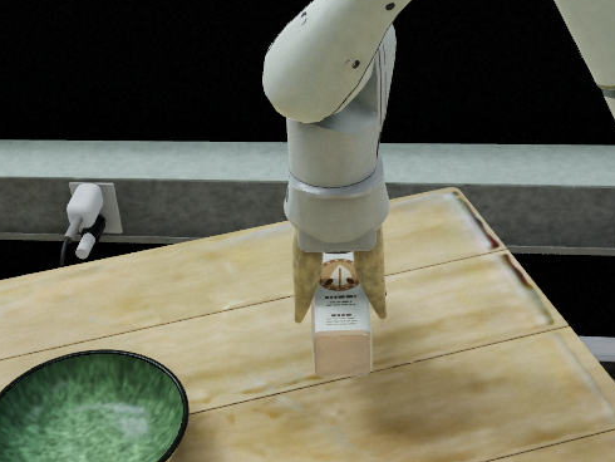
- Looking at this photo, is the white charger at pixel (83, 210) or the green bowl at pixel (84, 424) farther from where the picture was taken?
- The white charger.
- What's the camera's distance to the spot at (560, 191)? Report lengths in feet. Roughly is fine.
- Approximately 5 feet.
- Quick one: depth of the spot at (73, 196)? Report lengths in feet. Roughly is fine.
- Approximately 5 feet.
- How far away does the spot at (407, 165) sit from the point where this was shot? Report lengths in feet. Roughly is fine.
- Approximately 5 feet.
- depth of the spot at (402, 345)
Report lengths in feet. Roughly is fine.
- Approximately 4 feet.
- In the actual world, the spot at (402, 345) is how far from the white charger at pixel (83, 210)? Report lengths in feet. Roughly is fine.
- Approximately 2 feet.
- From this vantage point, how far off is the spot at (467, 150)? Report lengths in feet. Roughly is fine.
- Approximately 5 feet.
